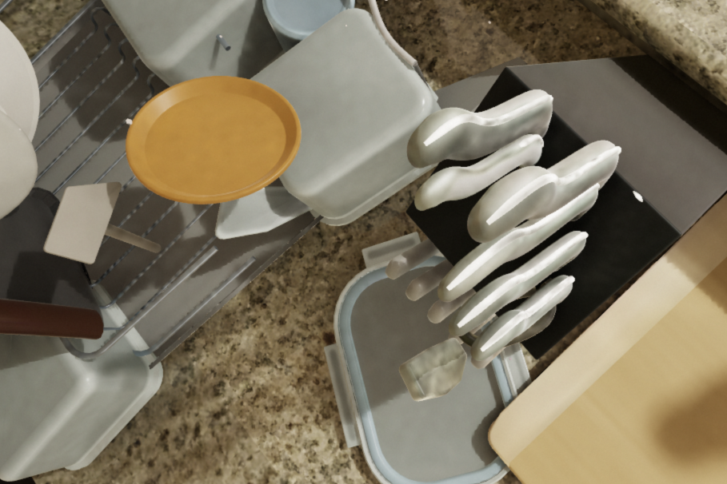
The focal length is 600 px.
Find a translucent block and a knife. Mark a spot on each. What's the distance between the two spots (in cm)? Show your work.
Translucent block: pixel (424, 368), depth ≈ 31.2 cm
Knife: pixel (537, 196), depth ≈ 21.8 cm
Difference in the image plane ≈ 9.4 cm
Depth difference = 31.2 − 21.8 = 9.4 cm
Total distance = √(difference in the image plane² + depth difference²) = √(9.4² + 9.4²) = 13.3 cm
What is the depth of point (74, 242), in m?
0.410
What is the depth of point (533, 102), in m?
0.284
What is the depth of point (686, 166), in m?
0.365
